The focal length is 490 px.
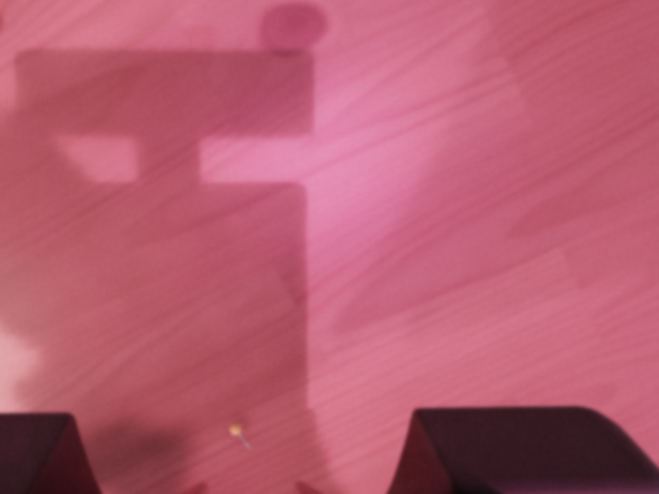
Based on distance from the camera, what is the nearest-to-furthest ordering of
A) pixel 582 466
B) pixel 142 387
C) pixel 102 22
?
pixel 582 466
pixel 102 22
pixel 142 387

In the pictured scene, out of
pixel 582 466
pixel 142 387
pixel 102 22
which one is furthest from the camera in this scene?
pixel 142 387

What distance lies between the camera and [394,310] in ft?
0.655

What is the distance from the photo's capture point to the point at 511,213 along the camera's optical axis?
0.197 meters

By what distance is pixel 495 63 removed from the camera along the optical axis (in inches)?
7.20

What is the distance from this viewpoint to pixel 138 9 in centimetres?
15.9

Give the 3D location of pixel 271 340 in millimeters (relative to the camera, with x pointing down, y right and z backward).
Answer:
(36, -24, -195)

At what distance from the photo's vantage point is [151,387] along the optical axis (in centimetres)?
19.2

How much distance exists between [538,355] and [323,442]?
0.093 metres

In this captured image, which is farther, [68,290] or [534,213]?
[534,213]

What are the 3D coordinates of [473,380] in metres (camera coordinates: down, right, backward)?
(0.053, 0.056, -0.212)

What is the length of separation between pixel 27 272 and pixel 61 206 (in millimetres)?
29

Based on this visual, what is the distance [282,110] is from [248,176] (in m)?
0.027

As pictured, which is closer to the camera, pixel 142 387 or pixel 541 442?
pixel 541 442

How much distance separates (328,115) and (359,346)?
0.090 m

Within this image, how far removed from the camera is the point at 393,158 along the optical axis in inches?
7.29

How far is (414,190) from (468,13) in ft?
0.211

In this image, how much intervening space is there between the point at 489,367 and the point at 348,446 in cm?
6.5

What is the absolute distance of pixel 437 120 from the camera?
0.606 ft

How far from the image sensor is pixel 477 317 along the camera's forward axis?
205 mm

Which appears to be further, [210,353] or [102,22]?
[210,353]

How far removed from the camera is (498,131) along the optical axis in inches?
7.44

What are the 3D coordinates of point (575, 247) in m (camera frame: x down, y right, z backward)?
(-0.001, 0.092, -0.204)
